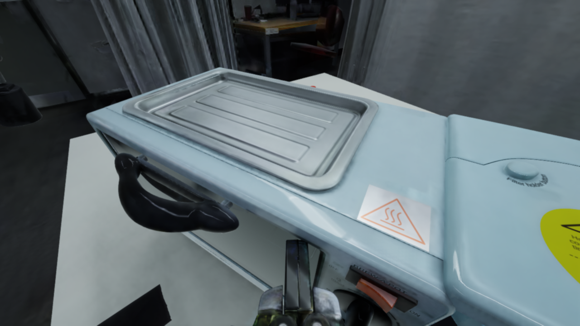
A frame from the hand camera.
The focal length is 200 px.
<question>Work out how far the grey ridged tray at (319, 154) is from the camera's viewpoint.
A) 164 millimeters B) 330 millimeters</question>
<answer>A)</answer>
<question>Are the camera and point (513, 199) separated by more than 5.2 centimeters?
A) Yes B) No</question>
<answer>A)</answer>
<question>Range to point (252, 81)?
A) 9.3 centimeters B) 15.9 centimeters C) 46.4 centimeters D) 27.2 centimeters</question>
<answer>D)</answer>
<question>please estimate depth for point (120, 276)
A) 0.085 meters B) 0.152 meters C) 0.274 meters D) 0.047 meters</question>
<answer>C)</answer>
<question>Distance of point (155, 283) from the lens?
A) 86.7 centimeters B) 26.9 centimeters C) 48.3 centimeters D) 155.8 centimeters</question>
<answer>B)</answer>
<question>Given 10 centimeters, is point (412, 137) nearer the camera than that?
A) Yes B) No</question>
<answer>B)</answer>
